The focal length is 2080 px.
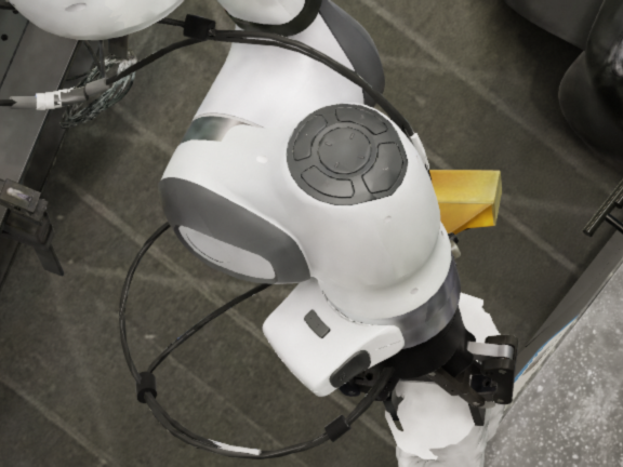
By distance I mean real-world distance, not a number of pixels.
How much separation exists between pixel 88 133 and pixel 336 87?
1245 millimetres

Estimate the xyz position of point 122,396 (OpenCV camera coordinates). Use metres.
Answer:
(-0.222, 0.192, 2.456)

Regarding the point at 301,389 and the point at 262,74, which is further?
the point at 301,389

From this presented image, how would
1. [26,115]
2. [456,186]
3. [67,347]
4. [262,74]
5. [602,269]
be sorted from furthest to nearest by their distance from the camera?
1. [67,347]
2. [602,269]
3. [26,115]
4. [456,186]
5. [262,74]

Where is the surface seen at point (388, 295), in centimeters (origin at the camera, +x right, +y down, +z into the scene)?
(4.8, 3.9, 129.8)

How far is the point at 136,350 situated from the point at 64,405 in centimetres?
10.7

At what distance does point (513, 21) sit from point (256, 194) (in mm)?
1408

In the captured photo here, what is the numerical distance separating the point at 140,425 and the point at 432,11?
63.5 centimetres

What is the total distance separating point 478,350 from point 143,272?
1.114 meters

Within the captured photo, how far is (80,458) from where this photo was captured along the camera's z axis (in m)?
2.433

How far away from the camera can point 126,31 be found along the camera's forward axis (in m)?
1.147

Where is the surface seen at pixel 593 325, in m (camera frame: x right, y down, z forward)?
(0.221, 0.073, 1.635)

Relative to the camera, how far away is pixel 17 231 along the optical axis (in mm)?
1784

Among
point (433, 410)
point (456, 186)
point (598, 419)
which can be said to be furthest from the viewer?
point (598, 419)

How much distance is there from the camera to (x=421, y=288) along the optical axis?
130.5 centimetres

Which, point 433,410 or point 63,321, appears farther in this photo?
point 63,321

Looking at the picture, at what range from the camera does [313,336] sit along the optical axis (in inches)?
52.75

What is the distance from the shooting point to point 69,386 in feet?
8.046

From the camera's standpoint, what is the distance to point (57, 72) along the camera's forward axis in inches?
69.52

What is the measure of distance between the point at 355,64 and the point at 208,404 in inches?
46.83

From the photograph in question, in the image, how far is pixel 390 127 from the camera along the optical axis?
4.065ft

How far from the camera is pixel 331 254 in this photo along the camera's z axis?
125.7 centimetres

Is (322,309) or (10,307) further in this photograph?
(10,307)
